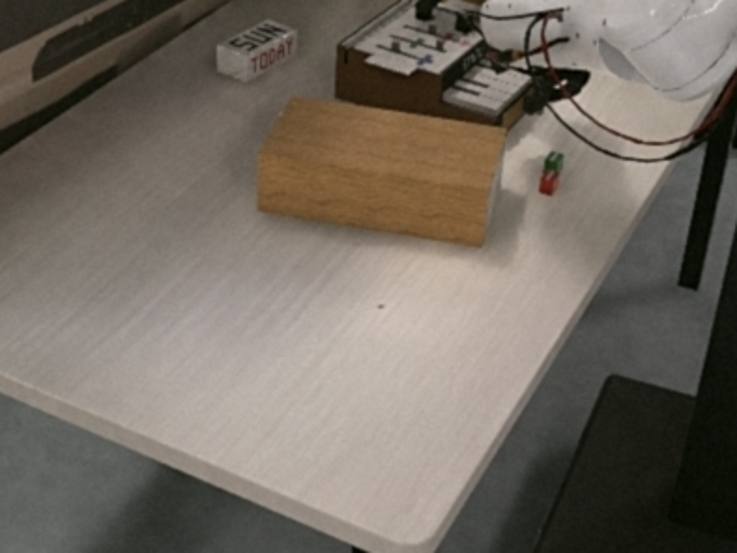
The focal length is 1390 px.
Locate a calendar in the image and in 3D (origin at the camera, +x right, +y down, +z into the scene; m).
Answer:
(244, 66), at (-0.167, -0.285, 1.894)

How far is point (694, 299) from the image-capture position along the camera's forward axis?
2818mm

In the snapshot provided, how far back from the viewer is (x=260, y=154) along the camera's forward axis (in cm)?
159.4

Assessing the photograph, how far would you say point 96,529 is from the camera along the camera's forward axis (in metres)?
2.229

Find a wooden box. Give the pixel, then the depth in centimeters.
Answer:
[358,169], 157.6 centimeters

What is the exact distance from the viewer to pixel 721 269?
291.2 cm

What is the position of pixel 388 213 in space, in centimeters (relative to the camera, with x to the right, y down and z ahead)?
(2.3, -7.2, 160.1)

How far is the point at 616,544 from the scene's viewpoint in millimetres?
2051

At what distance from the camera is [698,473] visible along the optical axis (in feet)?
6.642

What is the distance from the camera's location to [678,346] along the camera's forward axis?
8.813 ft

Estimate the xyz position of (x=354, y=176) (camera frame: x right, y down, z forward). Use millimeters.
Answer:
(-15, -114, 1583)

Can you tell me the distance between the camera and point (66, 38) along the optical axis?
1837 millimetres
